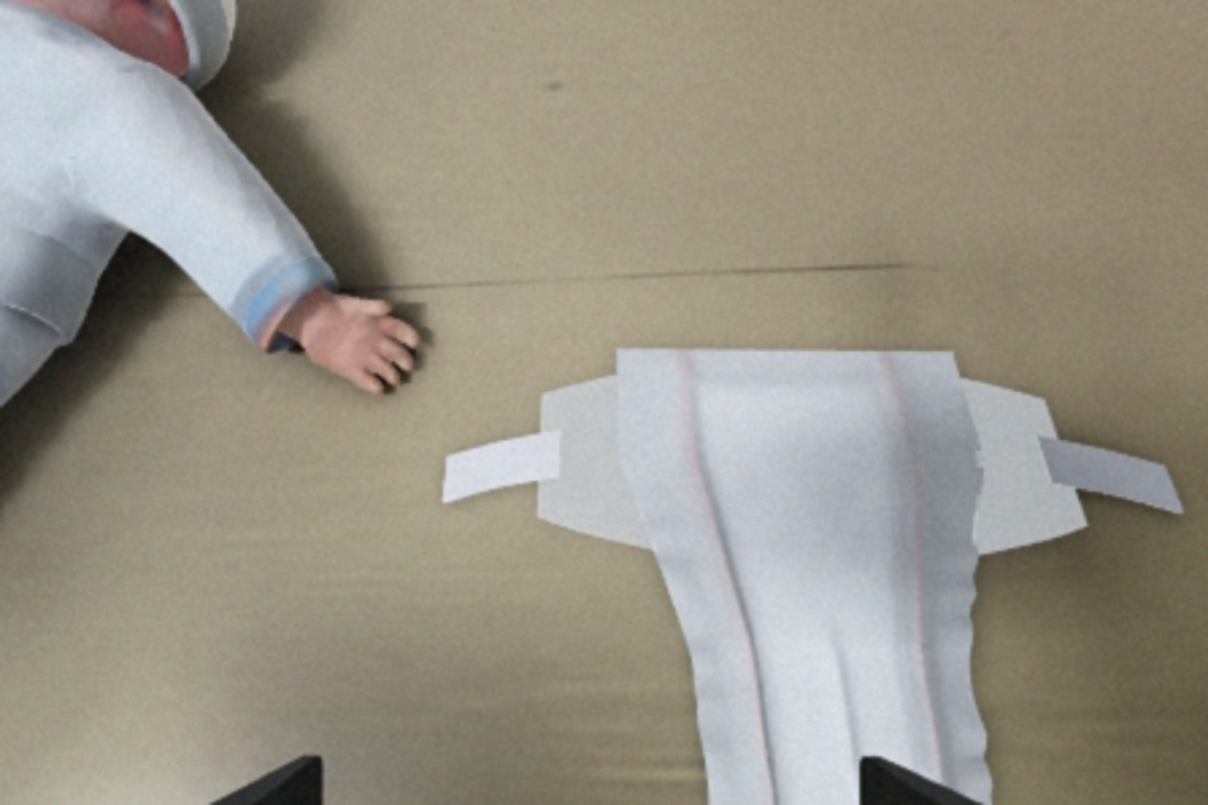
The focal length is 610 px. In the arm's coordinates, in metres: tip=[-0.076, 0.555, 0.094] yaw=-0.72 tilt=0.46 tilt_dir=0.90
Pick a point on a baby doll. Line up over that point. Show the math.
Baby doll: at (14, 182)
Where the gripper would land: (584, 686)
Offset right in the picture ~ -0.245 m
Offset up in the picture ~ 0.194 m
Picture right, in the arm's axes = (cos(yaw), sin(yaw)) = (cos(-0.72), sin(-0.72)) = (0.752, -0.659)
Picture up, in the arm's axes = (-sin(yaw), cos(yaw)) = (0.659, 0.752)
Move = offset right * picture right + offset up * picture up = -0.245 * (0.752, -0.659) + 0.194 * (0.659, 0.752) = (-0.056, 0.307) m
New position = tip + move = (-0.076, 0.555) + (-0.056, 0.307) = (-0.132, 0.862) m
Distance to move = sqrt((-0.056)**2 + 0.307**2) = 0.312 m
Already lined up (within 0.02 m)? 0.312 >= 0.02, so no
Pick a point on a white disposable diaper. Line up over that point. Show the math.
White disposable diaper: at (782, 517)
Where the gripper would land: (584, 686)
Offset right in the picture ~ 0.086 m
Offset up in the picture ~ 0.065 m
Picture right, in the arm's axes = (cos(yaw), sin(yaw)) = (cos(-0.72), sin(-0.72)) = (0.752, -0.659)
Picture up, in the arm's axes = (-sin(yaw), cos(yaw)) = (0.659, 0.752)
Move = offset right * picture right + offset up * picture up = 0.086 * (0.752, -0.659) + 0.065 * (0.659, 0.752) = (0.108, -0.008) m
New position = tip + move = (-0.076, 0.555) + (0.108, -0.008) = (0.032, 0.547) m
Distance to move = sqrt(0.108**2 + (-0.008)**2) = 0.108 m
Already lined up (within 0.02 m)? 0.108 >= 0.02, so no
